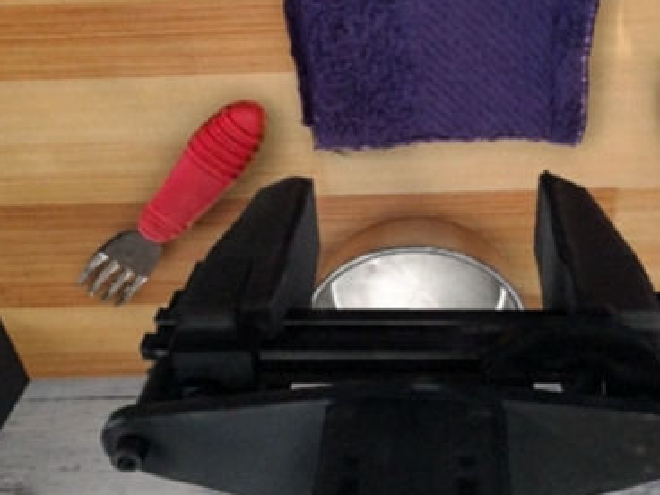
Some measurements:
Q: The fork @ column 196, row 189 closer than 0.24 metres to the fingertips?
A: yes
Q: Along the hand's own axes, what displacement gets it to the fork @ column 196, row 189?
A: left by 0.095 metres, then down by 0.058 metres, then forward by 0.104 metres
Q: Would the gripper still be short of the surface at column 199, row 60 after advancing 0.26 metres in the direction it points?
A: no
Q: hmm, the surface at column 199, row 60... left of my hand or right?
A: left
